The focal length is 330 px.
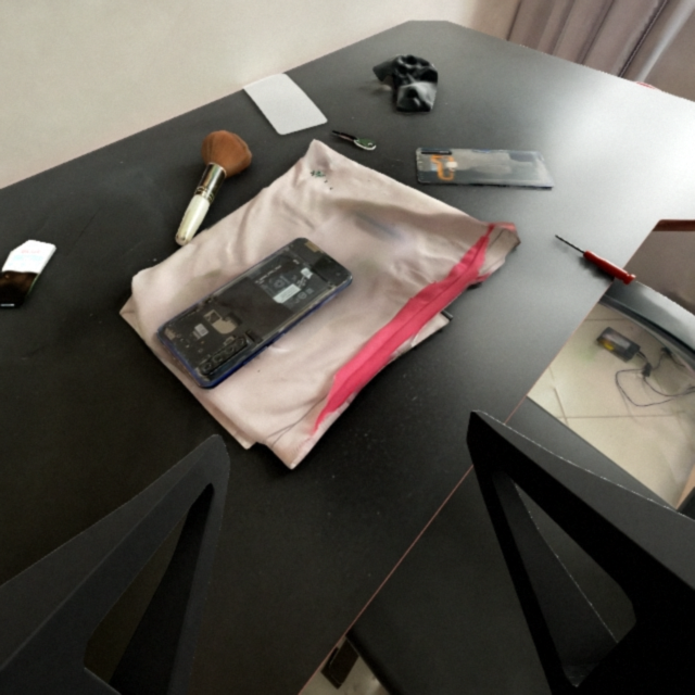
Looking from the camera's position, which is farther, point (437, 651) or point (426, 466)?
point (437, 651)

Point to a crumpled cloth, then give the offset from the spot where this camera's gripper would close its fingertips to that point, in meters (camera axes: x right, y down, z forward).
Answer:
(412,92), offset (0.090, -0.382, 0.343)

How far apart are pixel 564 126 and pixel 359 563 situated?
22.59 inches

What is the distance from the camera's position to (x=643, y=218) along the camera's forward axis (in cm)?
35.5

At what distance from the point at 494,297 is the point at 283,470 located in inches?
9.19

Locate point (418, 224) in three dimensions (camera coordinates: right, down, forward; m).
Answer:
(0.074, -0.128, 0.341)

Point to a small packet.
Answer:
(26,255)

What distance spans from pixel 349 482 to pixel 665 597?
0.190 metres

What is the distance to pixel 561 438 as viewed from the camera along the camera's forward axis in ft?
1.790

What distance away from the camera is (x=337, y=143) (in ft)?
1.384

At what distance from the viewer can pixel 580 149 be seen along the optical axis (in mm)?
420

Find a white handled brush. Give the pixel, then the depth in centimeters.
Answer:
(227, 150), 36.7 centimeters

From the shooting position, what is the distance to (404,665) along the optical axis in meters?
0.406

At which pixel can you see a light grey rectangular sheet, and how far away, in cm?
(280, 113), 45.3 cm

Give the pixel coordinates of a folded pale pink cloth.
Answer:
(388,315)

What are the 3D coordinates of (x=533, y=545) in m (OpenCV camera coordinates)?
(0.049, 0.052, 0.086)

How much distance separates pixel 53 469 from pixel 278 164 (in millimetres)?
371

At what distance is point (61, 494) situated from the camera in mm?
217

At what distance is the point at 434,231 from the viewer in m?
0.335

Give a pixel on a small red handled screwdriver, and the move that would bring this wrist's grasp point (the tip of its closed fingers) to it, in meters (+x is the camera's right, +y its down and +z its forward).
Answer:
(594, 257), offset (0.239, -0.117, 0.206)

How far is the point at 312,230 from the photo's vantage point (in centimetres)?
33.5

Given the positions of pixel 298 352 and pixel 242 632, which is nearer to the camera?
pixel 242 632
